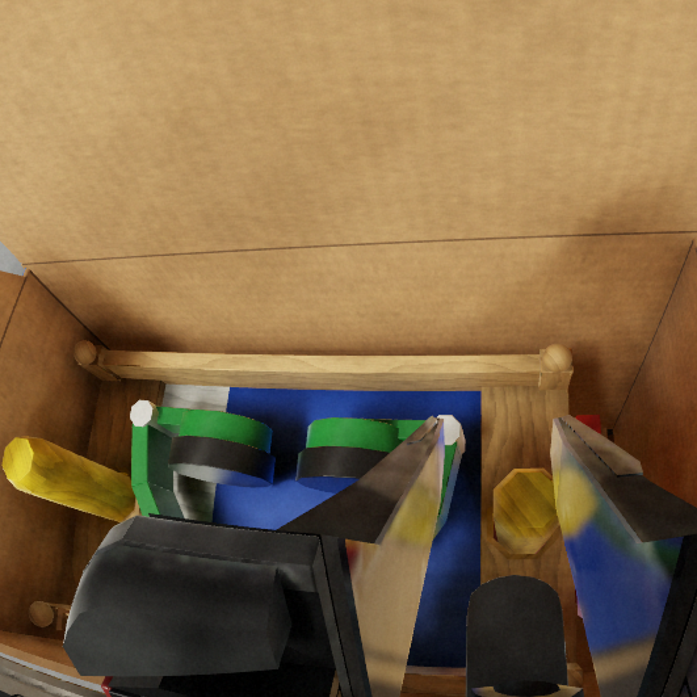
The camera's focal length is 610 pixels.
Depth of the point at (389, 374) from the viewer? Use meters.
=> 0.196 m.
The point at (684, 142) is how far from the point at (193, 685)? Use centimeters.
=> 13.8 cm.
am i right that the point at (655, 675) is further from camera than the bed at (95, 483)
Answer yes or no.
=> No.
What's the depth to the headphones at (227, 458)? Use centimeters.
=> 18.2 cm.
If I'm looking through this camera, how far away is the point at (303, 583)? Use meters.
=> 0.062 m.
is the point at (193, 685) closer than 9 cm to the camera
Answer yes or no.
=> Yes.
